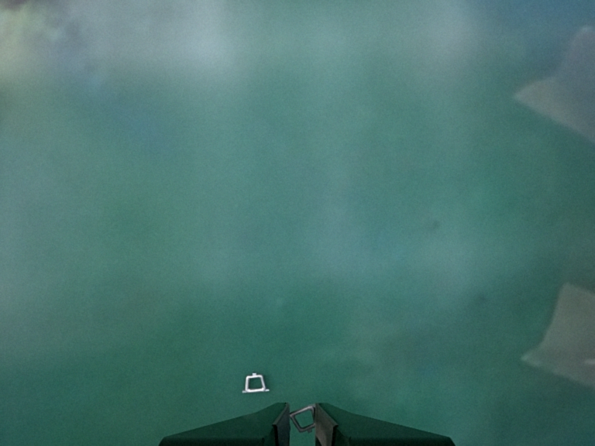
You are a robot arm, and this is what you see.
camera to the spot at 418,286 distance pls
Tell me briefly.
Its depth is about 7.0 inches.
Range to the spot at 63,402? Tell me briefly.
Depth: 7.1 inches.
what depth is the spot at 98,257 at
Tell me briefly.
The spot at 98,257 sits about 6.9 inches away.
Between the spot at 194,42 and the spot at 418,286, what's the distance? Tell me briefly.
Estimated: 5.7 inches.
